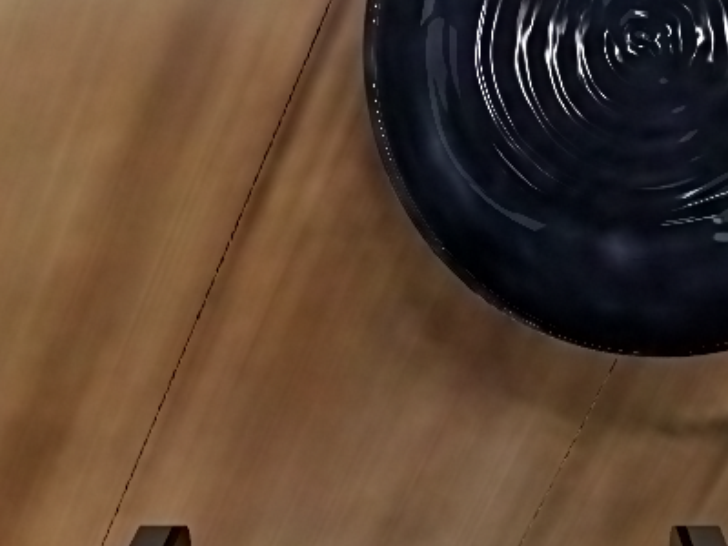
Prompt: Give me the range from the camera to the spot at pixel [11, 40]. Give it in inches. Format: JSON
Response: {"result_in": 16.5}

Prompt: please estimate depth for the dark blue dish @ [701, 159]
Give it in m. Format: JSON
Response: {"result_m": 0.430}

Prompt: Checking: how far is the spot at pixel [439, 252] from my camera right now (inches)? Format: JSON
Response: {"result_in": 15.2}

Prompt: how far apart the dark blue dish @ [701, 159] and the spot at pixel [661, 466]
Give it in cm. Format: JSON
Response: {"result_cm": 12.6}

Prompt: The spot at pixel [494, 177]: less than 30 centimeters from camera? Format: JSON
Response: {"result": false}

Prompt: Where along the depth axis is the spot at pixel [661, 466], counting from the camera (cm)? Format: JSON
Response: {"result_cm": 47.5}

